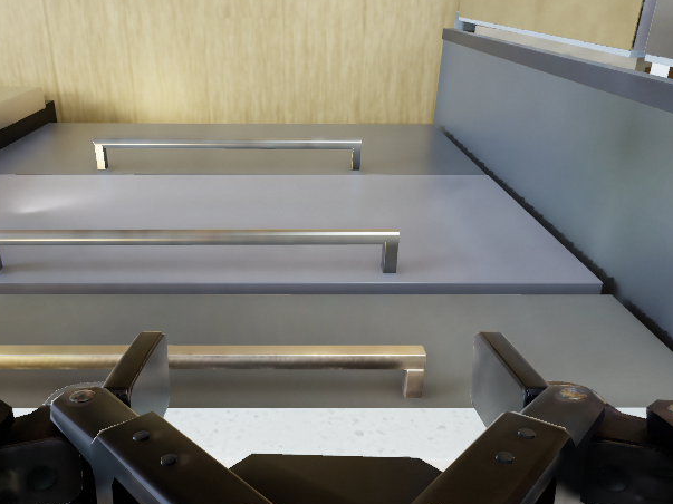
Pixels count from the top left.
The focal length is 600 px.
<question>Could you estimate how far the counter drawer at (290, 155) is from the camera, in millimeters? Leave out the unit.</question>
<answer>829</answer>
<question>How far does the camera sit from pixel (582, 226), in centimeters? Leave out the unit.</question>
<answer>55.5</answer>
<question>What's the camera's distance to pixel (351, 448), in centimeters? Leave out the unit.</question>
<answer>26.9</answer>
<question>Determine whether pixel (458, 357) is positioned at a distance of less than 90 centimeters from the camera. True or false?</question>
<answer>true</answer>
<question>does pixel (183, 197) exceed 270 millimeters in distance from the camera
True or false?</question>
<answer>true</answer>
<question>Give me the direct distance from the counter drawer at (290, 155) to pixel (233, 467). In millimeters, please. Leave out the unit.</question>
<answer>751</answer>
